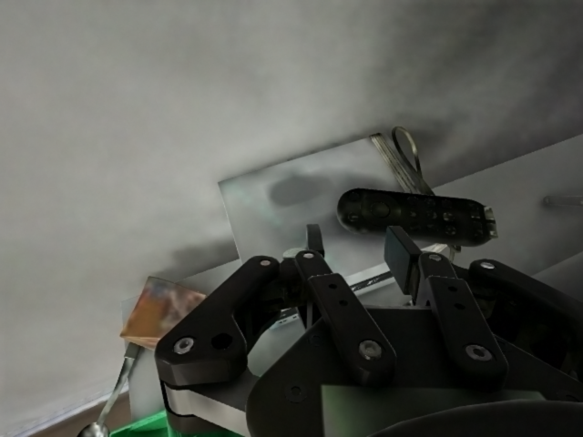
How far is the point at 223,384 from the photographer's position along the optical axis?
0.074 meters

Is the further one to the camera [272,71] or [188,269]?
[188,269]

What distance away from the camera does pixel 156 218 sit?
0.849ft

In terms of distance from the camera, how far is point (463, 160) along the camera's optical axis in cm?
44.8

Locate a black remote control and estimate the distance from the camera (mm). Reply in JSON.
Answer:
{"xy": [414, 215], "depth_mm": 213}

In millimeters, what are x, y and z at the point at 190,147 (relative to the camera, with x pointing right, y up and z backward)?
(-74, 52, -209)

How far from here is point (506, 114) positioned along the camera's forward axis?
0.377m

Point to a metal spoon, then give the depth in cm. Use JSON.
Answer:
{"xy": [91, 431], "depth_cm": 25.1}

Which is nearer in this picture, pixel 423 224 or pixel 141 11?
pixel 141 11

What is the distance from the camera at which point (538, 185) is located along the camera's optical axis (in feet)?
1.227

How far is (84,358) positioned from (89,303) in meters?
0.224

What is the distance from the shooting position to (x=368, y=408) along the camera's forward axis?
0.199ft

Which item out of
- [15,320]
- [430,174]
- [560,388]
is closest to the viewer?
[560,388]

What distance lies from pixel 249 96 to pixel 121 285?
0.271 m

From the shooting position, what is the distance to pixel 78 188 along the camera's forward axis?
0.654 feet

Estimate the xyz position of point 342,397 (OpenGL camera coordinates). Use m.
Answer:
(0.011, -0.039, -0.063)

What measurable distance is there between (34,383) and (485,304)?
0.674 meters

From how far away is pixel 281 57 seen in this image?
0.181 metres

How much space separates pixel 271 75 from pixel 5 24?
12.7cm
